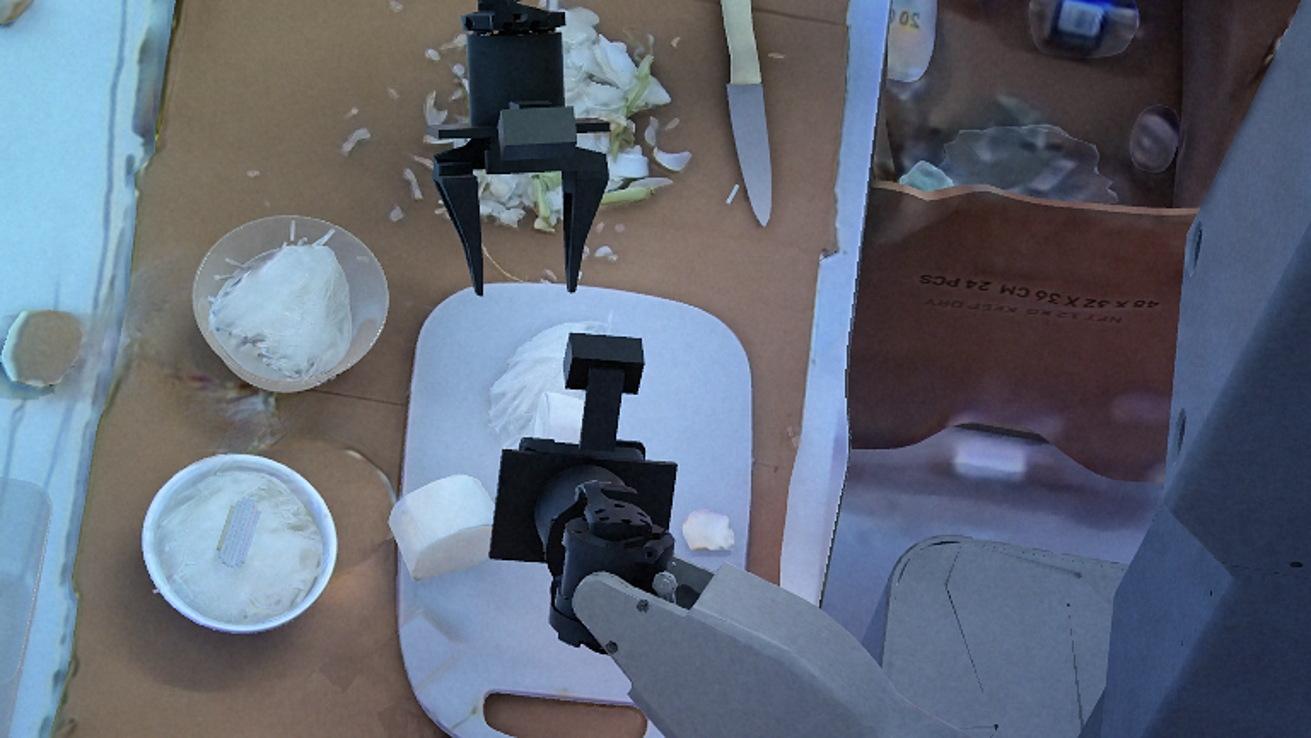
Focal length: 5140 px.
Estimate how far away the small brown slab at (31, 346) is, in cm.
315.3
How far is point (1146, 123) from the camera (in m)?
4.103
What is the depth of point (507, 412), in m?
3.154
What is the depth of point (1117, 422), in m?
3.915
